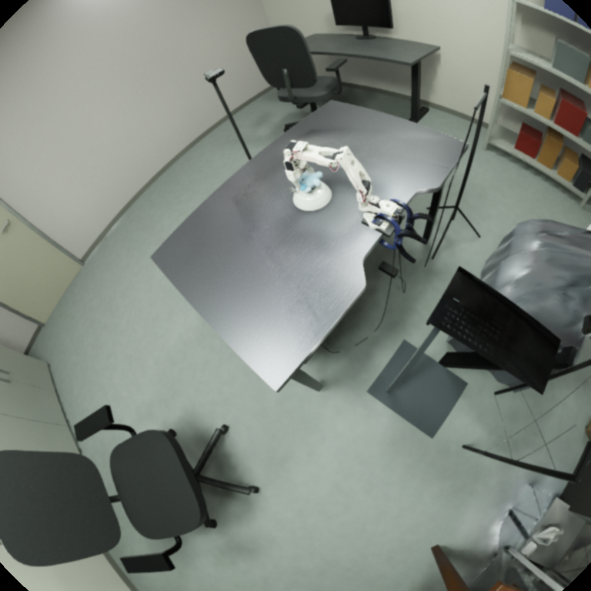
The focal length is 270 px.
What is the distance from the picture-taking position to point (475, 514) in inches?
33.45

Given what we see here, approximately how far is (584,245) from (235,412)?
1.965 m

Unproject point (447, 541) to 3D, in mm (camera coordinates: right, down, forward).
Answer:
(762, 1232, 825)

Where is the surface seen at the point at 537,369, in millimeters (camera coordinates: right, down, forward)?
(703, 216, 558)

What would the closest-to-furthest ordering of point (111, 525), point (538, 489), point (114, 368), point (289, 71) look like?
point (111, 525)
point (538, 489)
point (289, 71)
point (114, 368)

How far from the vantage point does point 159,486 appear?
32.84 inches

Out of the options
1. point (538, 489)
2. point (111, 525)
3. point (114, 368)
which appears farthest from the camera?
point (114, 368)

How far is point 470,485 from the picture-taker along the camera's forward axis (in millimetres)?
932

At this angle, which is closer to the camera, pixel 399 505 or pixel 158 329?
pixel 399 505

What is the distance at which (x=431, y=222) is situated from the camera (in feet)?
4.506

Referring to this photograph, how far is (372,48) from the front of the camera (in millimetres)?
1524

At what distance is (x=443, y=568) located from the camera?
2.012ft

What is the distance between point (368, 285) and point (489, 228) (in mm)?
939

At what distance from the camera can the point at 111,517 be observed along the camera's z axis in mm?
697

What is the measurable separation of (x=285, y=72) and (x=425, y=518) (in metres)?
2.842

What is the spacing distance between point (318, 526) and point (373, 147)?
1.764 m

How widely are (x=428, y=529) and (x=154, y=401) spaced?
174.9 centimetres

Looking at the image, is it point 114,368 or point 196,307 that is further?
point 114,368

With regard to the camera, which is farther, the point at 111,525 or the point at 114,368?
the point at 114,368

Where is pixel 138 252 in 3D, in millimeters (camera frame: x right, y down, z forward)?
(-1382, -375, 2121)

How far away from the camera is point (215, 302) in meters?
0.830

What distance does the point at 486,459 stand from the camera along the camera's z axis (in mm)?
962

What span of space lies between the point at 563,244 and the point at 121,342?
9.050 ft
